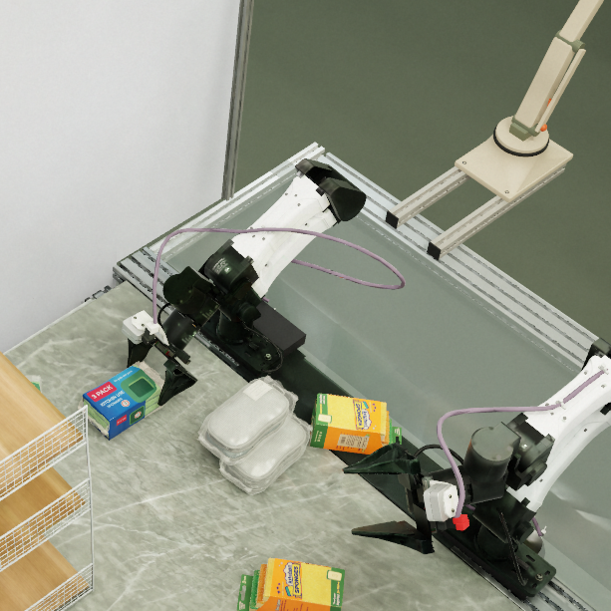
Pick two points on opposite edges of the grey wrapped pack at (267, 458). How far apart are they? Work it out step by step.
Real size ≈ 17.3 cm
Edge pixels: (231, 482), (311, 430)
Size in pixels = √((311 − 231)² + (482 − 430)²) = 95 px
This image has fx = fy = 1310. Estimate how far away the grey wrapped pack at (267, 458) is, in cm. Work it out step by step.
Depth = focal length × real size / size in pixels = 1310 × 17.3 / 95 = 238.6 cm
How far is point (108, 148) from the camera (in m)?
2.349
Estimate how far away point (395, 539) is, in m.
1.855
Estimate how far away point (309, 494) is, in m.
2.245
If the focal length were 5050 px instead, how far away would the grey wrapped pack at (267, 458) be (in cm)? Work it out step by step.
Depth = focal length × real size / size in pixels = 5050 × 17.3 / 95 = 919.6 cm
